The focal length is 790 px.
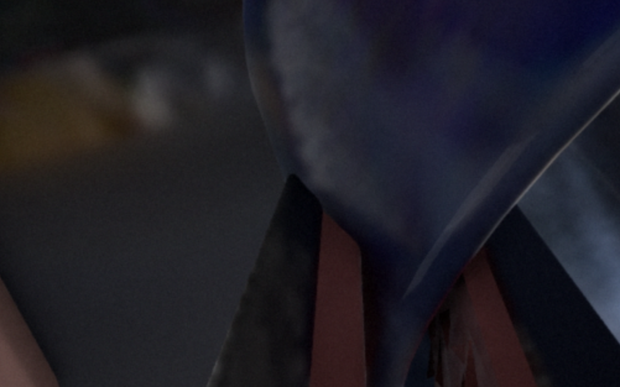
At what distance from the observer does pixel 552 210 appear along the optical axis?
0.381 feet

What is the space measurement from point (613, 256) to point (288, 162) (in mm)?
59

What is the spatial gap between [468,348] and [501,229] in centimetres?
1.2

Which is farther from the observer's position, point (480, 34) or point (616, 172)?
point (616, 172)

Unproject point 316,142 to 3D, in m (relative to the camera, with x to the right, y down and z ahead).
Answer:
(0.001, -0.004, 0.066)

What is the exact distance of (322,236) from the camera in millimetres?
61

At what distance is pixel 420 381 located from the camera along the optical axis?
8.7 centimetres

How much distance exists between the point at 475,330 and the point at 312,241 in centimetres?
1.6

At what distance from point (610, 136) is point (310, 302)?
0.084 meters

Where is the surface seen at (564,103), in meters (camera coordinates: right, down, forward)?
(0.014, -0.005, 0.043)

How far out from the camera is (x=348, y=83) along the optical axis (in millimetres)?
61

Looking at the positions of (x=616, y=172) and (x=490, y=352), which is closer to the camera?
(x=490, y=352)

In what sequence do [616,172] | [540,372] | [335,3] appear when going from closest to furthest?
[540,372]
[335,3]
[616,172]

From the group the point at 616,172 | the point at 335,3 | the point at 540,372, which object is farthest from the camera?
the point at 616,172

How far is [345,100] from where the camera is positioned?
2.39 inches

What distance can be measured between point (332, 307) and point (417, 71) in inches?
0.67

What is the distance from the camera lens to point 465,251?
49mm

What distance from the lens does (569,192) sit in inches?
4.61

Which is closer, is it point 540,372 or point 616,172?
point 540,372

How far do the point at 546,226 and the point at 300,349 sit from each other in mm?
79

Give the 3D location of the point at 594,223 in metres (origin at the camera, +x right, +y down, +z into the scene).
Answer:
(0.042, 0.004, 0.114)

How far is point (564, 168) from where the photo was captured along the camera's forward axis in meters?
0.119

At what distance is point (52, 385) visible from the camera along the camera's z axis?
0.253 meters
